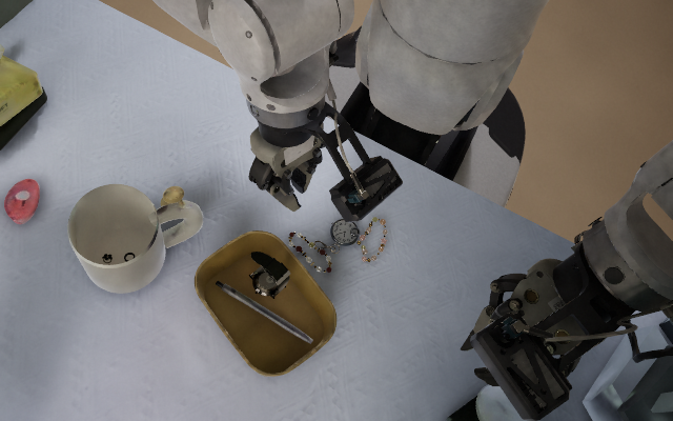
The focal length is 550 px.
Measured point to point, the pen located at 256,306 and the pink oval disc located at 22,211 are 32.2 centimeters apart.
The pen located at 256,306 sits 69.5 centimeters from the camera.
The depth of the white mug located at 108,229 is 71.8 centimeters.
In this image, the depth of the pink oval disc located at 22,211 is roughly 70.6 centimeters.
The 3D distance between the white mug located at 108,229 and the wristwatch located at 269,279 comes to 21.8 centimeters.
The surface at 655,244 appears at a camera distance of 40.9 centimeters.
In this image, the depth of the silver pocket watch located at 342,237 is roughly 76.8 centimeters.
